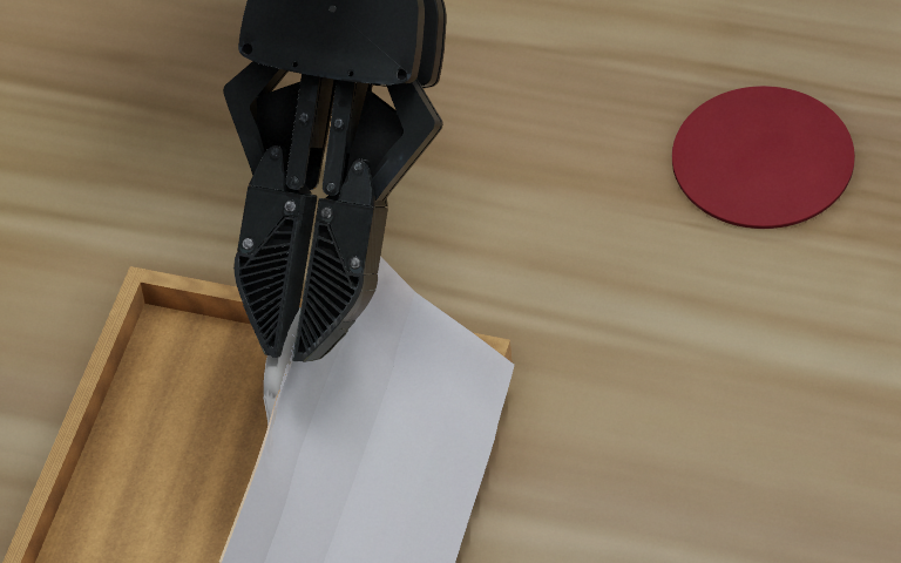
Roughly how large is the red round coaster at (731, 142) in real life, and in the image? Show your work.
Physical span ≈ 9.0 cm
Edges: (672, 157), (855, 157)
Span in the image = 855 − 672 = 183 px
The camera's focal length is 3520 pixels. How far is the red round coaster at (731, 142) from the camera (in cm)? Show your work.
Distance = focal length × physical span / span in the image = 3520 × 9.0 / 183 = 173.1 cm
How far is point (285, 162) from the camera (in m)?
1.487
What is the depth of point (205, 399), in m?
1.661
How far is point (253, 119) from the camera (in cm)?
149.1
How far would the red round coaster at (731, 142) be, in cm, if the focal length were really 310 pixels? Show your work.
Distance = focal length × physical span / span in the image = 310 × 9.0 / 183 = 15.2 cm
